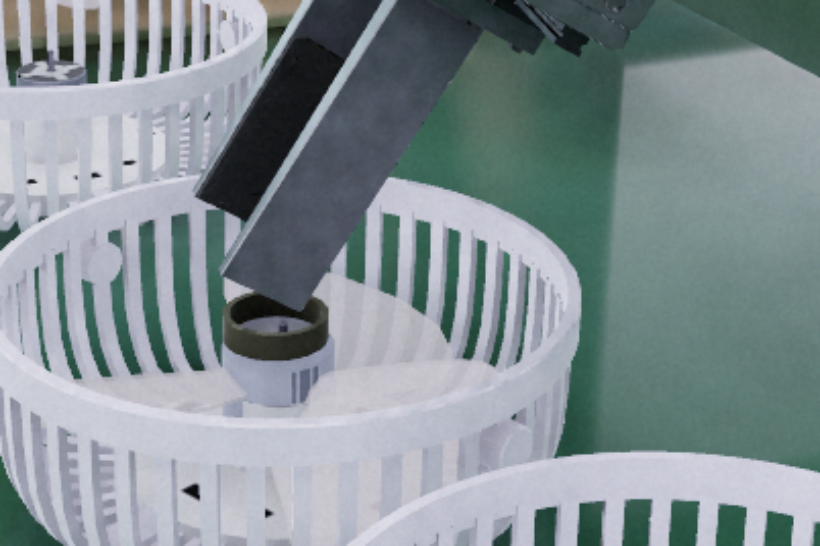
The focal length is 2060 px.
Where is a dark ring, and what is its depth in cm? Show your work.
Pixel: (264, 347)
Edge pixels: (222, 325), (327, 325)
Size in pixels = 327 − 222 = 105 px
Actual size ≈ 2.8 cm
Distance from the camera = focal length × actual size ÷ size in pixels = 2060 × 2.8 ÷ 105 = 54.9 cm
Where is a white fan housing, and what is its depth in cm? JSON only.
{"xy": [86, 475], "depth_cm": 49.3}
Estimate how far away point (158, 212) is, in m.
0.608
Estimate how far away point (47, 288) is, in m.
0.580
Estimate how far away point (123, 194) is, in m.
0.600
